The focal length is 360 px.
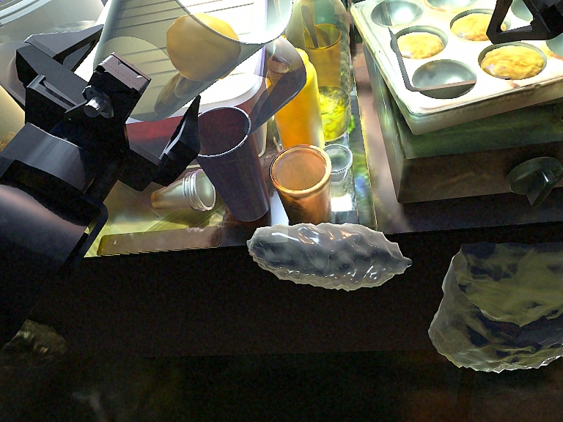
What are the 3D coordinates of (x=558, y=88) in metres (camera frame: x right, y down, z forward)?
(0.270, -0.120, 0.355)

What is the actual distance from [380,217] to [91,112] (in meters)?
0.367

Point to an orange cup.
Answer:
[308, 201]

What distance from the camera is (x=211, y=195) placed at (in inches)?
21.42

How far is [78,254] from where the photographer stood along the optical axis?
0.808 feet

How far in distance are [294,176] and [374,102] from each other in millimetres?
224

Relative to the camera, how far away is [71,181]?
0.790 feet

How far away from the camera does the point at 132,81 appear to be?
0.686 ft

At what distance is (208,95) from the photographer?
465 mm

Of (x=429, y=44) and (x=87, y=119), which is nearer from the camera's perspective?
(x=87, y=119)

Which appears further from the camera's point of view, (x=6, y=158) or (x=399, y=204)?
(x=399, y=204)

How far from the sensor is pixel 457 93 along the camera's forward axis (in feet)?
1.274

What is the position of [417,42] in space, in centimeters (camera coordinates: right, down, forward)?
(15.8, -19.5, 42.3)

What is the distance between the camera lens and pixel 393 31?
1.475ft

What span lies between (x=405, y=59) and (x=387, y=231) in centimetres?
20.5

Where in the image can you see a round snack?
(519, 58)

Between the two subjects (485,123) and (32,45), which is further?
(485,123)

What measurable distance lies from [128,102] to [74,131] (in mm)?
77

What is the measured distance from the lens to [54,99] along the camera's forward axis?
0.820ft
